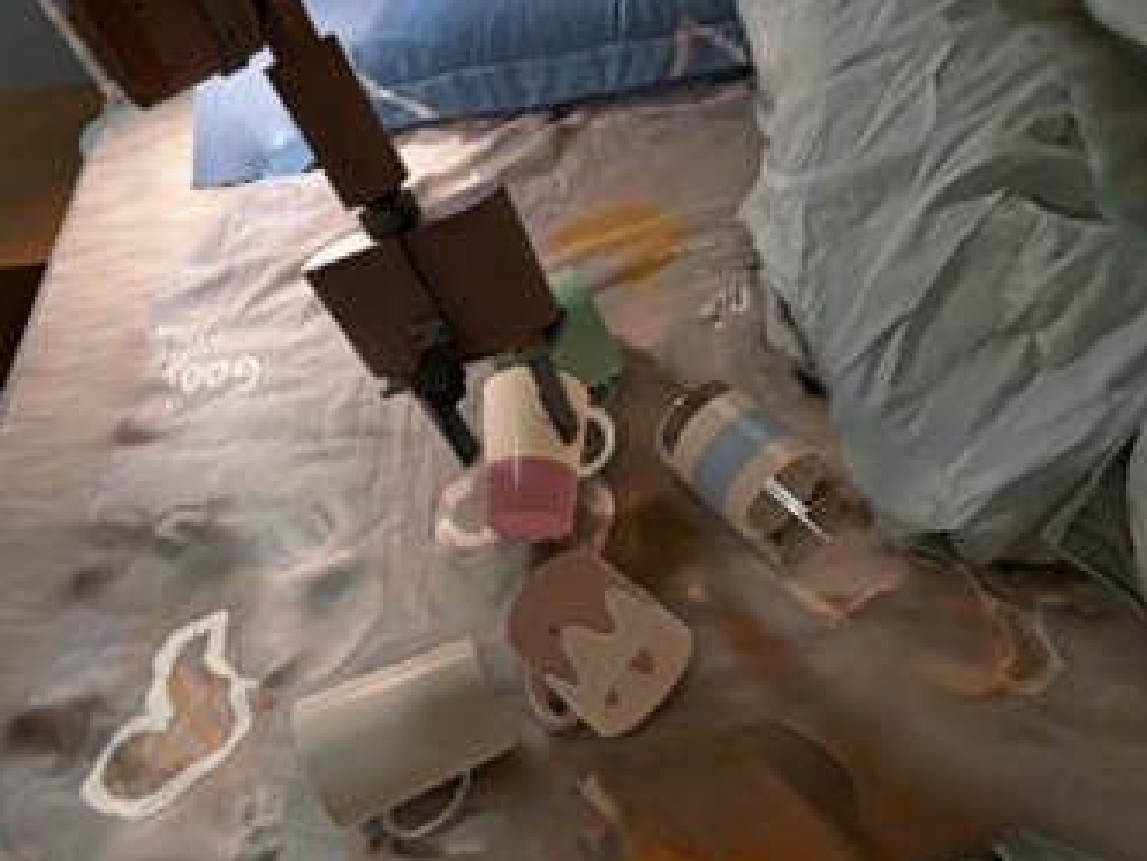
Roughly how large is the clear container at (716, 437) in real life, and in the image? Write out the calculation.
Physical size: about 14.8 cm
Endpoints: (675, 401), (832, 539)
Size in pixels = sqrt((832 - 675)^2 + (539 - 401)^2) = 209 px
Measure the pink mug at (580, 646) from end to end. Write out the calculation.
Physical size: about 11.6 cm
Endpoints: (518, 595), (654, 708)
Size in pixels = sqrt((654 - 518)^2 + (708 - 595)^2) = 177 px
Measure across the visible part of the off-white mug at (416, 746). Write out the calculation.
Physical size: about 11.2 cm
Endpoints: (310, 786), (504, 714)
Size in pixels = sqrt((504 - 310)^2 + (786 - 714)^2) = 207 px
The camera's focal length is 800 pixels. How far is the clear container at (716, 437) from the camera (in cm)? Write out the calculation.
Depth = focal length * physical size / size in pixels = 800 * 14.8 / 209 = 56.7 cm
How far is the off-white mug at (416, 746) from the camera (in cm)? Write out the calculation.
Depth = focal length * physical size / size in pixels = 800 * 11.2 / 207 = 43.3 cm
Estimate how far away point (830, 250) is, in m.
0.614
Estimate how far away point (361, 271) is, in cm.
48.8
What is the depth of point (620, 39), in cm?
81.0
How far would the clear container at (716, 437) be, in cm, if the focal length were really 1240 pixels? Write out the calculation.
Depth = focal length * physical size / size in pixels = 1240 * 14.8 / 209 = 87.8 cm
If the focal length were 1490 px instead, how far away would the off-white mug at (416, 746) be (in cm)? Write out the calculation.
Depth = focal length * physical size / size in pixels = 1490 * 11.2 / 207 = 80.6 cm
